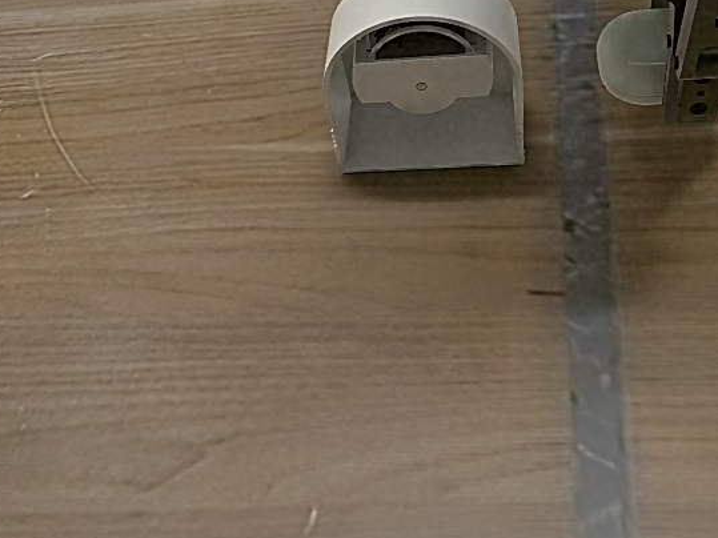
(1) is the spot at pixel (x=561, y=91) further away than 16 inches from cam
A: Yes
B: No
Solution: A
(2) Estimate the distance between the camera and the spot at pixel (x=312, y=512).
A: 16.6 inches
B: 10.7 inches
Solution: A
(3) Where along the depth axis is the spot at pixel (x=664, y=340), counting from the camera?
A: 3.2 inches
B: 10.0 inches
C: 17.7 inches
D: 5.6 inches
Solution: C
(4) So how far away from us is the spot at pixel (x=341, y=332) in this picture?
A: 18.4 inches
B: 29.3 inches
Solution: A
(5) Now find how far the spot at pixel (x=664, y=340) is from the spot at pixel (x=341, y=332).
A: 6.8 inches
B: 4.8 inches
Solution: B
(6) The spot at pixel (x=489, y=429) — depth?
A: 5.2 inches
B: 9.4 inches
C: 2.8 inches
D: 17.1 inches
Solution: D
(7) The spot at pixel (x=312, y=512) from the spot at pixel (x=561, y=91), distance?
A: 4.2 inches
B: 8.9 inches
Solution: B
